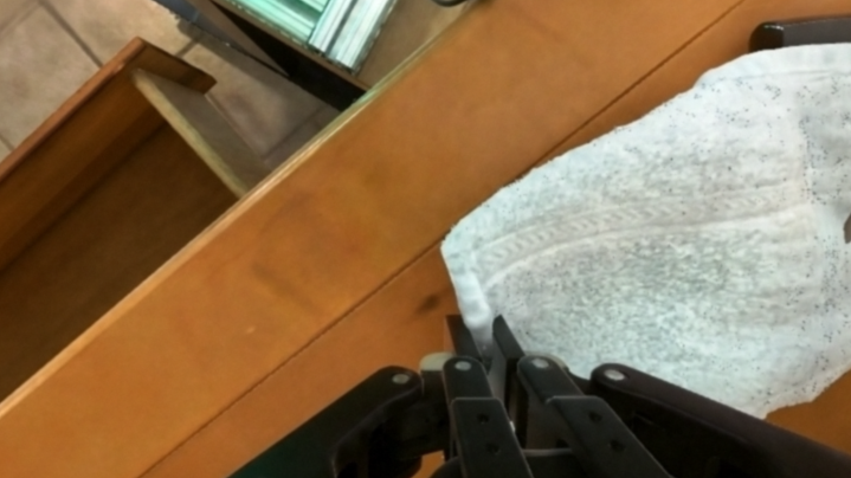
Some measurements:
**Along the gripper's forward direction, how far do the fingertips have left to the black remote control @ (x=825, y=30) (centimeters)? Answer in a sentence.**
Looking down the gripper's axis, the fingertips are behind the black remote control @ (x=825, y=30) by 5.9 cm.

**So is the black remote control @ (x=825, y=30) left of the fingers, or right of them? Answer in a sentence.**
To reach the black remote control @ (x=825, y=30), the hand has to go right.

